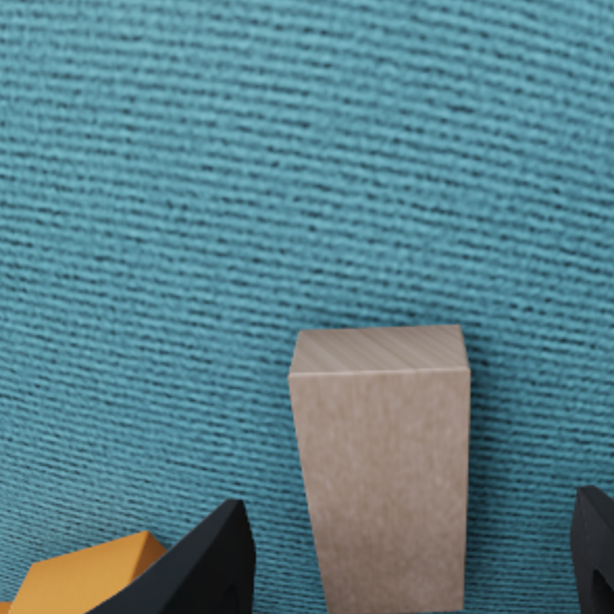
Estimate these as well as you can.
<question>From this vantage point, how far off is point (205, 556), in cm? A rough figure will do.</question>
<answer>I'd estimate 9 centimetres.</answer>
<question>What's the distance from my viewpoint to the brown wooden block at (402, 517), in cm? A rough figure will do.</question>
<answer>Roughly 11 centimetres from the viewpoint.</answer>
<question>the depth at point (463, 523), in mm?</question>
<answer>It's about 106 millimetres away.</answer>
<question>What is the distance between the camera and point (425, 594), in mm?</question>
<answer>Point (425, 594) sits about 116 millimetres away.</answer>
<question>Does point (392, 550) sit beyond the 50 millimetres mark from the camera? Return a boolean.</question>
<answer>True</answer>
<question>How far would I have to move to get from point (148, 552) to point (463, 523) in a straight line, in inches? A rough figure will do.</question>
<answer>Somewhere around 3 inches.</answer>
